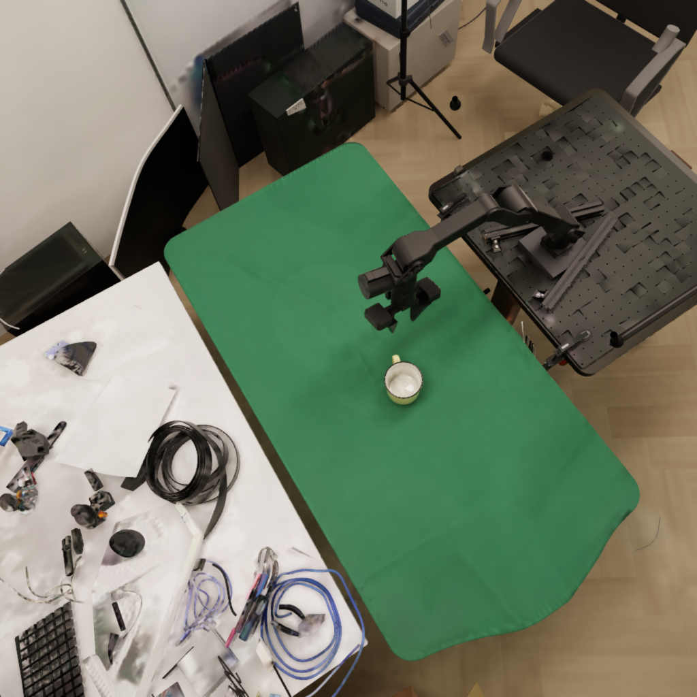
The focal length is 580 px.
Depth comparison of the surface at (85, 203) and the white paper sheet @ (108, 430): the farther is the surface at (85, 203).
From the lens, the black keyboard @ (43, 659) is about 1.35 meters away.
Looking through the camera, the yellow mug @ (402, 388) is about 1.51 meters away.
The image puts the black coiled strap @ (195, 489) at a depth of 1.40 meters.
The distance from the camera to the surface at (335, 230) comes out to 1.71 meters.
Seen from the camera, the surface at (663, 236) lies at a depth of 1.58 meters.
